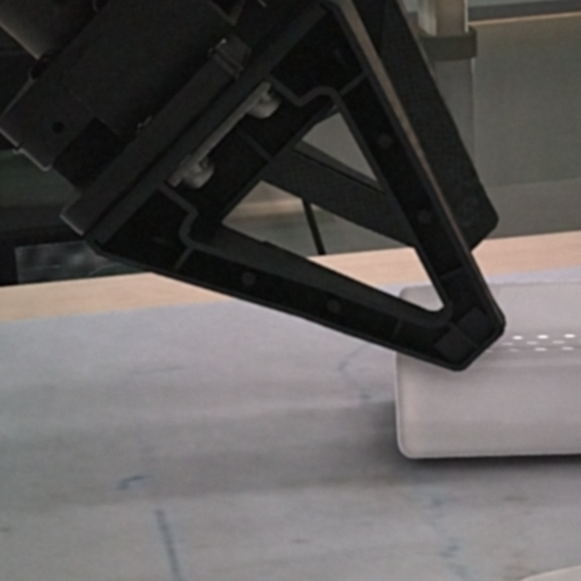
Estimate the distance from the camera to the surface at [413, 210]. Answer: ~45.6 centimeters.
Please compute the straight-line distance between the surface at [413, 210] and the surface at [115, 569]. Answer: ~9.1 centimeters.
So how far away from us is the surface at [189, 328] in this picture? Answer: ~58.6 centimeters.
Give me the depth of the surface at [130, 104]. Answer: ~44.1 centimeters.
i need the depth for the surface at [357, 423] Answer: ~51.7 centimeters.
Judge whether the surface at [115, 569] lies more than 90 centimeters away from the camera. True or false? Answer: False.
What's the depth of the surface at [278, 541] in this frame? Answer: ~45.8 centimeters.
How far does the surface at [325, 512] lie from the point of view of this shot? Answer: ~47.1 centimeters.
